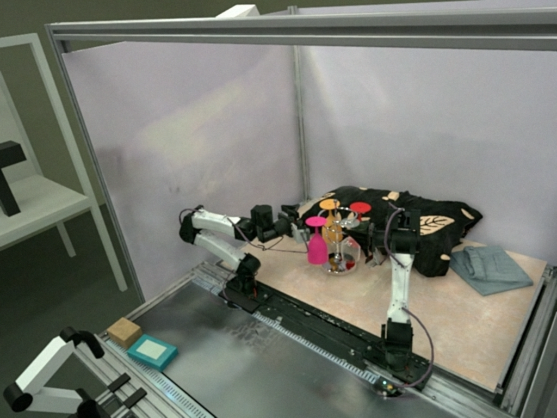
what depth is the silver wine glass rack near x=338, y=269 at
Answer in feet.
5.3 ft.

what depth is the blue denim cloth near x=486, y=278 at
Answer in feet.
4.9 ft.

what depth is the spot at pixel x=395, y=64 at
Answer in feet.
5.3 ft.

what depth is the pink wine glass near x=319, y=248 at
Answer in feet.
5.0 ft.

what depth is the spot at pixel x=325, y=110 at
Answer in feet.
6.4 ft.

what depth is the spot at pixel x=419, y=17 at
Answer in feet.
1.6 ft.

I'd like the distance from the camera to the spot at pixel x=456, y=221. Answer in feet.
5.3 ft.

